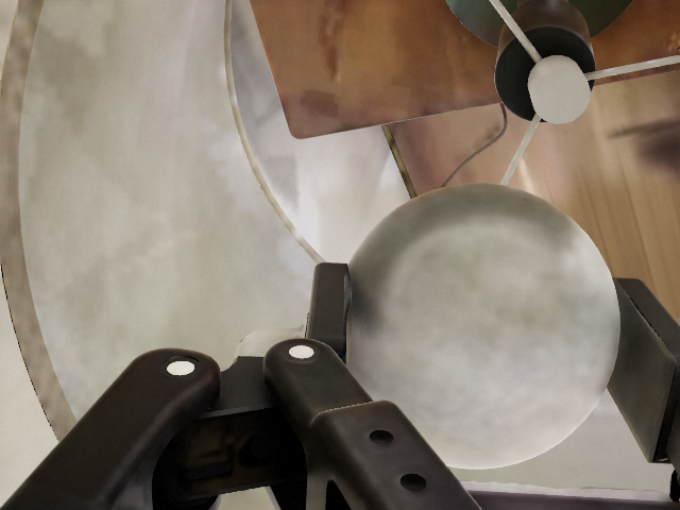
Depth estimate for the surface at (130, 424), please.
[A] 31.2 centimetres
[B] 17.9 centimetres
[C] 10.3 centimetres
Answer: [C]
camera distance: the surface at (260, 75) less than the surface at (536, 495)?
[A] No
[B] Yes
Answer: [A]
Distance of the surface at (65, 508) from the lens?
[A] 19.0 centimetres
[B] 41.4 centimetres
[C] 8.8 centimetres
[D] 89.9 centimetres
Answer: [C]
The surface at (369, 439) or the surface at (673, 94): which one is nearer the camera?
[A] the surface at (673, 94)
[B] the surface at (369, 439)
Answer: [B]
